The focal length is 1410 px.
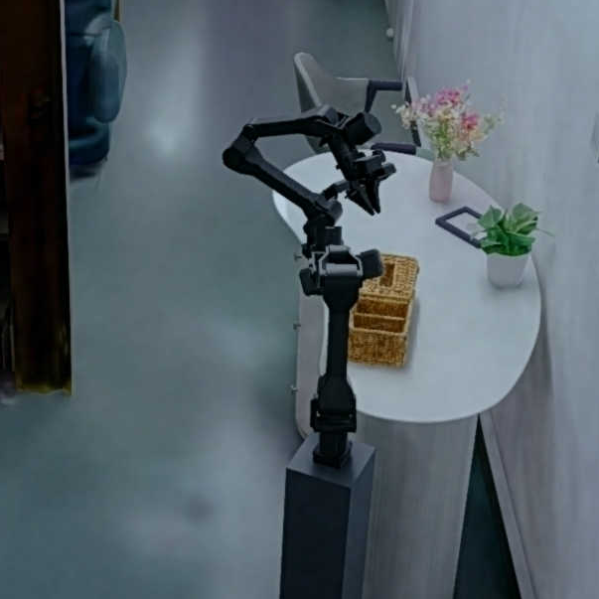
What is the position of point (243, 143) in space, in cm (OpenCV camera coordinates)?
(-13.2, -37.1, 335.8)

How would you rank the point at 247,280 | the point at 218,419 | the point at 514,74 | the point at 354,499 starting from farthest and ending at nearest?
the point at 247,280, the point at 218,419, the point at 514,74, the point at 354,499

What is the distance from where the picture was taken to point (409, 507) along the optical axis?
3.180 metres

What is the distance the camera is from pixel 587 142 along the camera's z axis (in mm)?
3035

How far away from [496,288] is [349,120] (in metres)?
0.551

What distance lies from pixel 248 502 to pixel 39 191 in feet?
3.361

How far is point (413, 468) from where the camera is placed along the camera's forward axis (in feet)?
10.225

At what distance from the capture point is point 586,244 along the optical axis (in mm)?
3030

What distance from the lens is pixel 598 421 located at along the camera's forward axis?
2.915 metres

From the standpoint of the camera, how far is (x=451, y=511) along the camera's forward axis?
3.236 m

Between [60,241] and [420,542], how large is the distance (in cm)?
138.5

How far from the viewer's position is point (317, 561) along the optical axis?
9.583 feet

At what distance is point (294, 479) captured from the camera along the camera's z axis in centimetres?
282.9

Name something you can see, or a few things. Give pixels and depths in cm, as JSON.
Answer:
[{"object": "pink vase", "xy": [445, 173], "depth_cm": 369.1}, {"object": "green plant", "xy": [503, 232], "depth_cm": 334.0}]

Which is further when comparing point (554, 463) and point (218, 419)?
point (218, 419)

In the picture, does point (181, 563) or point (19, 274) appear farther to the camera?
point (19, 274)

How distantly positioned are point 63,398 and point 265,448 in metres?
0.639

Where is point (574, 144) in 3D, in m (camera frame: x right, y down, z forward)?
(0.614, -0.346, 3.148)
